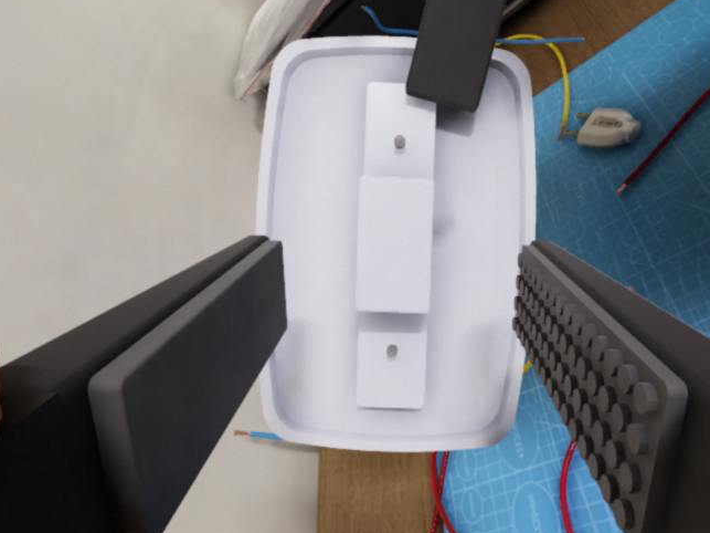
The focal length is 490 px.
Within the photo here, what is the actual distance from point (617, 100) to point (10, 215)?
1.534ft

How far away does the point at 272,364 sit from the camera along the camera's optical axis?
15.6 cm

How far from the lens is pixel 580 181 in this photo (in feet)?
1.274

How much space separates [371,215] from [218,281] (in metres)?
0.061

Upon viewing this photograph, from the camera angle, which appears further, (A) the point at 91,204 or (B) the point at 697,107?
(A) the point at 91,204

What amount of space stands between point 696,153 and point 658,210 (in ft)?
0.164

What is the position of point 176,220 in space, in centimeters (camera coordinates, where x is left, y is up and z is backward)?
(15.8, 4.0, -47.7)

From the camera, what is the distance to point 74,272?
0.381 meters

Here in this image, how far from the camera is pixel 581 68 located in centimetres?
45.6

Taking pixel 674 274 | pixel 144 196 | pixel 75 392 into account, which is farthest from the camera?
pixel 144 196

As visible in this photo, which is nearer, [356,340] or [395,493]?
[356,340]

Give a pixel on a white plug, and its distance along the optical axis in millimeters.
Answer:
(604, 127), 380 millimeters

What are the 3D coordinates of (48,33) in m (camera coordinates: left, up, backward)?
(0.259, 0.198, -0.476)

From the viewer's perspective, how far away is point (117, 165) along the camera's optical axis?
459mm

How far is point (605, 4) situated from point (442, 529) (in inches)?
19.91

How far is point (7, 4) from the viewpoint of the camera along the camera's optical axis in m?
0.459

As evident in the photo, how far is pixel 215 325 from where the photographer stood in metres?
0.071

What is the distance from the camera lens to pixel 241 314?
8.2 centimetres
